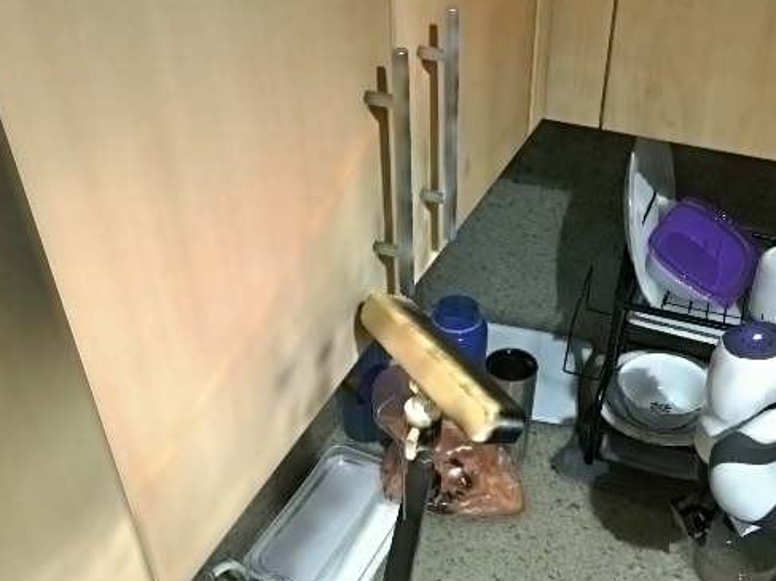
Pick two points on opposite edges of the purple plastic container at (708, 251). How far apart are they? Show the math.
Real size ~ 14.9 cm
Edge pixels: (664, 218), (748, 281)
Size in pixels = sqrt((748 - 664)**2 + (281 - 218)**2) = 105 px
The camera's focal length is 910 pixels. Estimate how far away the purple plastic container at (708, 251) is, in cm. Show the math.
Depth = focal length * real size / size in pixels = 910 * 14.9 / 105 = 129.1 cm
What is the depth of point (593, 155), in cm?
145.8
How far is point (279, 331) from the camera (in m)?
0.63
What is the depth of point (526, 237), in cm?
160.4
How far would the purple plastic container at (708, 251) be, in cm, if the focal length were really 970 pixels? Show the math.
Depth = focal length * real size / size in pixels = 970 * 14.9 / 105 = 137.6 cm
